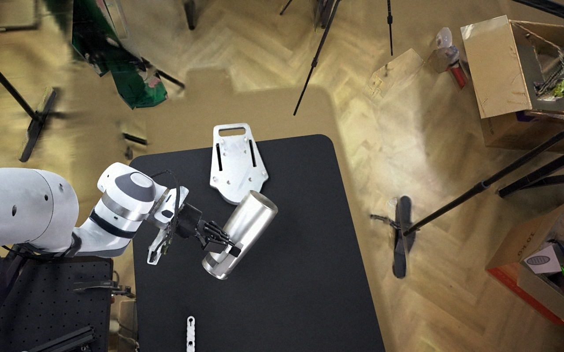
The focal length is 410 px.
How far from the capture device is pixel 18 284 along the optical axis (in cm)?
106.8

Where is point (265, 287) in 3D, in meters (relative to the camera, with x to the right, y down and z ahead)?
(-0.049, 0.335, 1.222)

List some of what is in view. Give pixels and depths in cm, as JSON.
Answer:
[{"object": "silver flask", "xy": [250, 229], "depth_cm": 101.9}, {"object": "metal plate", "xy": [238, 169], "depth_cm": 132.2}]

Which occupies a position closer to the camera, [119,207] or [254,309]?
[119,207]

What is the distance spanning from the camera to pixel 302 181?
1358 mm

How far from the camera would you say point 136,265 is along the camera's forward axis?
1.206 meters

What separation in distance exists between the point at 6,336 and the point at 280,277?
721 millimetres

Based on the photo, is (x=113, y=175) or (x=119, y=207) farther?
(x=113, y=175)

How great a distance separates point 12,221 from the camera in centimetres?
53.5

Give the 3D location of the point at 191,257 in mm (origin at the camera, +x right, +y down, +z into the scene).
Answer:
(-271, 246, 1231)

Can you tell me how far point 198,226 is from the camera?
957 mm

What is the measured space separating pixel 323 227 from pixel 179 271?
0.461 m

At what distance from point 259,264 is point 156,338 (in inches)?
13.82

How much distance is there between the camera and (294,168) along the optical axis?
1373 millimetres

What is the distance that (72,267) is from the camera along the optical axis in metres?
1.095

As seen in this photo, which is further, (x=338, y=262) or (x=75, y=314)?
(x=338, y=262)

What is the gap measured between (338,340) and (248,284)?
1.007 feet

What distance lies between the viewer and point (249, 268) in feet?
4.062
